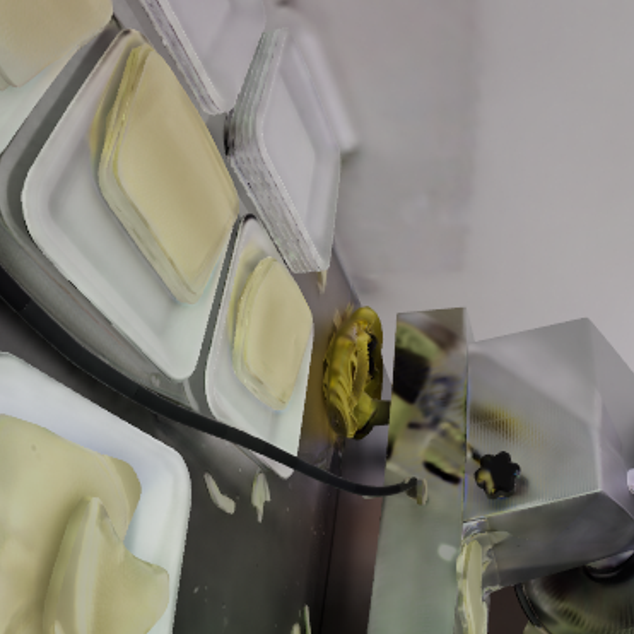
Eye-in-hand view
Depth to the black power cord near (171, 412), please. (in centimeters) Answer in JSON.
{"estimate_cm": 27.8}
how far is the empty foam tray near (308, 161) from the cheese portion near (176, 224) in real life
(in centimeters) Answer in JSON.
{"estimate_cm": 22.0}
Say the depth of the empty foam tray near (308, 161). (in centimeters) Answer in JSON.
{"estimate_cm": 48.7}
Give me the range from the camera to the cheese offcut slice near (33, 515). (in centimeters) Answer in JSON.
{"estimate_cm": 18.7}
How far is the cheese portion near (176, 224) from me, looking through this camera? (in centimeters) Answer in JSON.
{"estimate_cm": 29.3}
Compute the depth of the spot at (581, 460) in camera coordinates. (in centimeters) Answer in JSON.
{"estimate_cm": 49.0}
